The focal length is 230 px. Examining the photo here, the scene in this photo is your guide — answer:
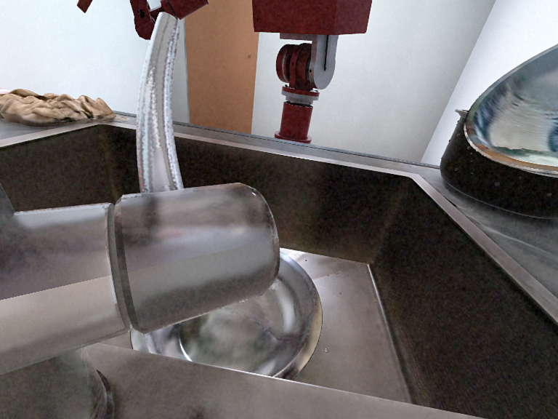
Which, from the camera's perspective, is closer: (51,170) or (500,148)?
(500,148)

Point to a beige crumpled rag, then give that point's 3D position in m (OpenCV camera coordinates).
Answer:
[27,109], at (-0.369, -0.147, 0.342)

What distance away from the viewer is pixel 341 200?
418 millimetres

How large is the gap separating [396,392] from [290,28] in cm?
78.4

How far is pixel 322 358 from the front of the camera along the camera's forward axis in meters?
0.30

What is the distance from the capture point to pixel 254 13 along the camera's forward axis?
0.67 meters

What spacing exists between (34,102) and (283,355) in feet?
1.66

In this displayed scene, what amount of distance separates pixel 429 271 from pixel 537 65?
22.7cm

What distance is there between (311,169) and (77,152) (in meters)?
0.37

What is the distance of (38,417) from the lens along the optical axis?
0.177ft

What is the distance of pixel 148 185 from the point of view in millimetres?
61

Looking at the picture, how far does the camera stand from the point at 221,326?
0.31 metres

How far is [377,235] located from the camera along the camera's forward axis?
44.4 cm

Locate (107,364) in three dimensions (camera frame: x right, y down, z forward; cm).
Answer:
(-7.4, 6.7, 10.0)

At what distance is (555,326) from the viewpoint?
15.8cm

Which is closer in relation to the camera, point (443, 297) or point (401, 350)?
point (443, 297)

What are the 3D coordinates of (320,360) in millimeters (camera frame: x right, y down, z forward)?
(53, 193, 298)

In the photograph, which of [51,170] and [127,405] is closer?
[127,405]
